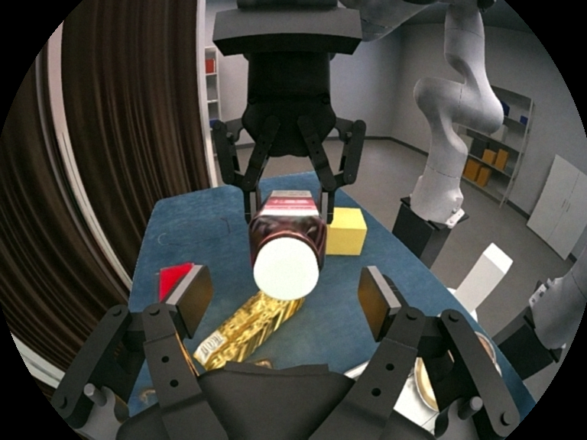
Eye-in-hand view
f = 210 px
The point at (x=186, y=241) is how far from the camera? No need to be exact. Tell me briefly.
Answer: Approximately 43 cm.
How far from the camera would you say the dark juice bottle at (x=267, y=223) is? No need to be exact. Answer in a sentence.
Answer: Its depth is about 14 cm.
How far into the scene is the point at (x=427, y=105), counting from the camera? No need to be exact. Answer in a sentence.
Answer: It's roughly 39 cm from the lens.
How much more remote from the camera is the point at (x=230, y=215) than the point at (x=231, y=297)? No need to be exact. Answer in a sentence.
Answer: Depth difference is 19 cm.
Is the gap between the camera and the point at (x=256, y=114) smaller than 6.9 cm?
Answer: no
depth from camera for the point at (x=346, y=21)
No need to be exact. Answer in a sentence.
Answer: The depth is 8 cm.
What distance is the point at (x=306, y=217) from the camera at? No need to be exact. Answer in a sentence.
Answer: I'd estimate 14 cm.
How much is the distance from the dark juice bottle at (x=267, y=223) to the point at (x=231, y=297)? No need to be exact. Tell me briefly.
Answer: Best guess: 24 cm.
